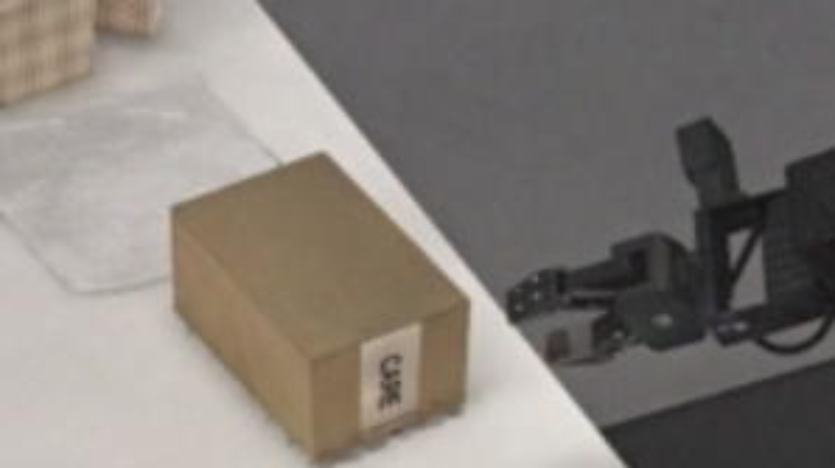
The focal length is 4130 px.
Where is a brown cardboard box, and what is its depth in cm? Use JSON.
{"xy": [298, 256], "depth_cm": 318.1}
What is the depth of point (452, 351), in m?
3.172
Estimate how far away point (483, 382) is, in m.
3.246
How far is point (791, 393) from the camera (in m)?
4.134
